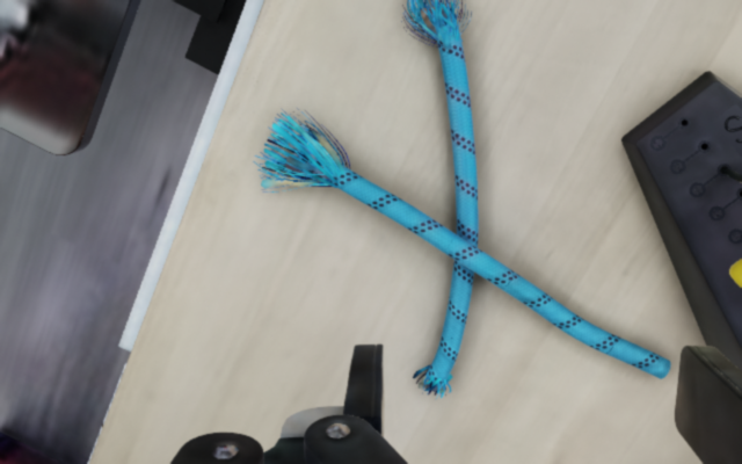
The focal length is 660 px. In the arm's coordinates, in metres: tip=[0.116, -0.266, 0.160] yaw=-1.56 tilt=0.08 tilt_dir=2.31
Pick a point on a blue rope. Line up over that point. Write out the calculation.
Blue rope: pixel (322, 165)
Spot straight below the gripper: (474, 182)
Error right in the picture ≈ -0.086 m
Error up in the picture ≈ 0.011 m
Picture right, in the arm's axes = (cos(yaw), sin(yaw)) = (cos(-1.56), sin(-1.56)) = (0.011, -1.000)
Picture up, in the arm's axes = (-sin(yaw), cos(yaw)) = (1.000, 0.011)
Move = error right * picture right + error up * picture up = -0.086 * (0.011, -1.000) + 0.011 * (1.000, 0.011) = (0.010, 0.086) m
Goal = tip + move = (0.116, -0.266) + (0.010, 0.086) = (0.126, -0.180) m
Length of the move = sqrt(0.010^2 + 0.086^2) = 0.087 m
Already lined up (within 0.02 m)? 0.087 >= 0.02, so no
